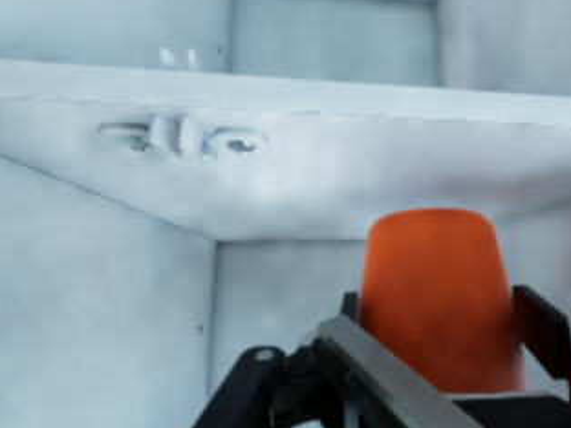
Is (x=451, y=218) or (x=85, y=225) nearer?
(x=451, y=218)

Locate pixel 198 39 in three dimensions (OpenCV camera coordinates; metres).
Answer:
(-0.059, -0.142, 0.308)

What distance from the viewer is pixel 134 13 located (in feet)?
0.69

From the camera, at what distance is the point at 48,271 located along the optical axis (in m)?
0.15

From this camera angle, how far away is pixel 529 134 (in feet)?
0.28

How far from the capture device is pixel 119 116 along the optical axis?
9.8cm

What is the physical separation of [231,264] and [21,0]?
0.25m

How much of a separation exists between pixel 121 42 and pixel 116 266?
0.361 ft

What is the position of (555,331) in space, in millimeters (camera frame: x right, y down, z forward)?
(92, 40, 96)

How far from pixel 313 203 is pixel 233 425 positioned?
4.80 inches

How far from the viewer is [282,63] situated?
39.2cm

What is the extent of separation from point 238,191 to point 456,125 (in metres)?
0.10

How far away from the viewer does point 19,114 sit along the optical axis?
102 millimetres

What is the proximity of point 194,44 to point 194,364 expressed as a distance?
0.832ft

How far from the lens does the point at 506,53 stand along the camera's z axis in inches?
8.79

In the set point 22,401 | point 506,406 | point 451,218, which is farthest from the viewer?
point 22,401

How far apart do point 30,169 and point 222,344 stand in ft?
0.79

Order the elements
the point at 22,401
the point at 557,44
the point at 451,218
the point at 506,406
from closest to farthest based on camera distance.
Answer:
1. the point at 506,406
2. the point at 451,218
3. the point at 22,401
4. the point at 557,44

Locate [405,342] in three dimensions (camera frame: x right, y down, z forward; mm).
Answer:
(45, 46, 117)

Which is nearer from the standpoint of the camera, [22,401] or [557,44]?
[22,401]

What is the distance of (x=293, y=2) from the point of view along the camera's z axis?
40.5 centimetres

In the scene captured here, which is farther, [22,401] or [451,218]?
[22,401]

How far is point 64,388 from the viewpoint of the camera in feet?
0.54
